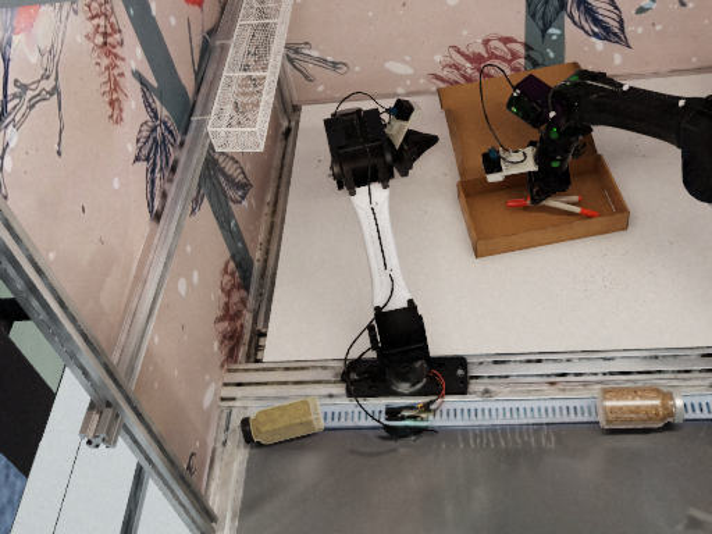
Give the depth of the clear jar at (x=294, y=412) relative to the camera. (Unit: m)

1.28 meters

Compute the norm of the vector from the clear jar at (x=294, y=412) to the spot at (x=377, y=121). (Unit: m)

0.48 meters

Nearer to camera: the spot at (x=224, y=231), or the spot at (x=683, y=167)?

The spot at (x=683, y=167)

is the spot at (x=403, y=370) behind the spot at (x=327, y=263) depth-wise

Nope

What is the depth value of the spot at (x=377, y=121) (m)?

1.26 meters

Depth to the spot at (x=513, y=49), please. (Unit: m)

1.77 meters

